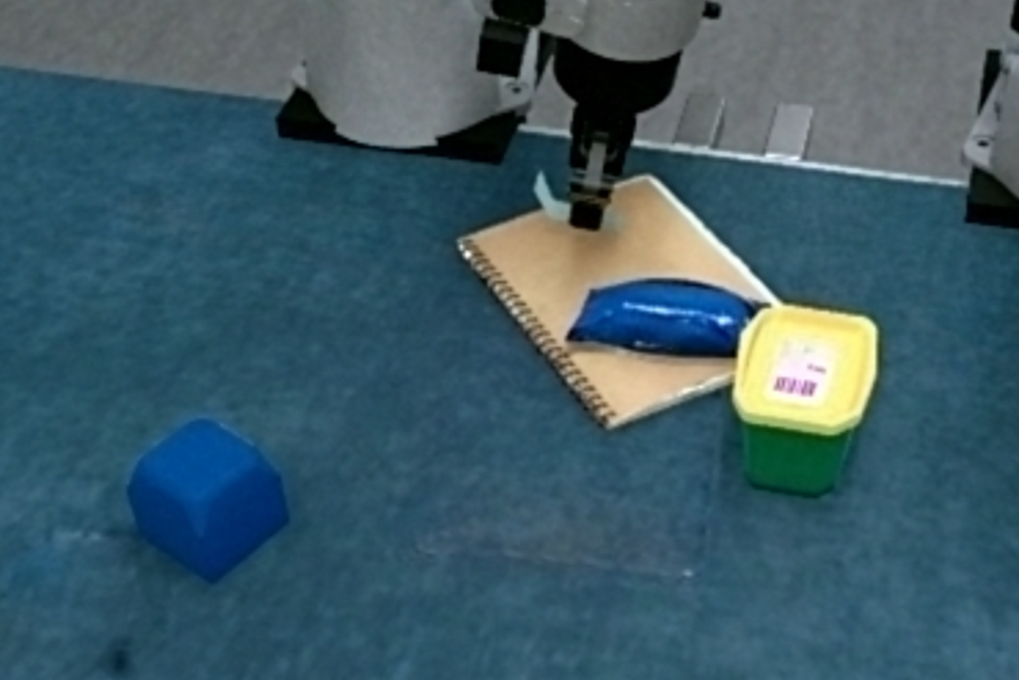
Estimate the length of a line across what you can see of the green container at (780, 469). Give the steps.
True size ≈ 5.5 cm
Opposite edges: (743, 456), (842, 463)
Size in the image = √((842 - 743)² + (463 - 456)²) = 99 px
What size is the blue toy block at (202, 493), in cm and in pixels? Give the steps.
True size ≈ 7.9 cm
Opposite edges: (160, 442), (250, 553)
Size in the image = √((250 - 160)² + (553 - 442)²) = 143 px
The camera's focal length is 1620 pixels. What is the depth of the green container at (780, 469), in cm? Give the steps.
Depth = focal length × true size / size in the image = 1620 × 5.5 / 99 = 90.0 cm
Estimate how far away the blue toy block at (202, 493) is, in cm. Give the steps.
Depth = focal length × true size / size in the image = 1620 × 7.9 / 143 = 89.5 cm
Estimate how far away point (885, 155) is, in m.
2.45
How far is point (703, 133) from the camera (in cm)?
125.1
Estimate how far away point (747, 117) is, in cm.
253.2
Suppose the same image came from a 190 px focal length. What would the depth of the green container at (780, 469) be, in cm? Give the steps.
Depth = focal length × true size / size in the image = 190 × 5.5 / 99 = 10.6 cm
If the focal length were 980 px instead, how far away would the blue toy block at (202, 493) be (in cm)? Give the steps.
Depth = focal length × true size / size in the image = 980 × 7.9 / 143 = 54.1 cm
